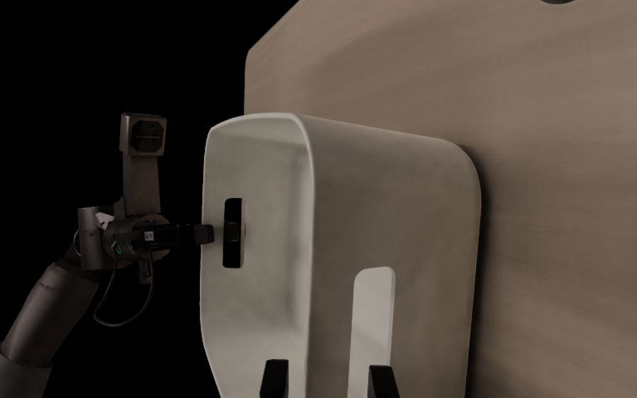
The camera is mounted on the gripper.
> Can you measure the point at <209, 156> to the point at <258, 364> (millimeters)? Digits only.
190
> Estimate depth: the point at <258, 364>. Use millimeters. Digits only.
380
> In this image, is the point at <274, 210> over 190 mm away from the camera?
Yes.
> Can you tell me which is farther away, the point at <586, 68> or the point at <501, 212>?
point at <501, 212>
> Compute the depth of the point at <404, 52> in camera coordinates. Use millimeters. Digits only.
291
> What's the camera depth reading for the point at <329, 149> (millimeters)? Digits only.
185
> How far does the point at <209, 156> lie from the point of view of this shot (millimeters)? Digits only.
423
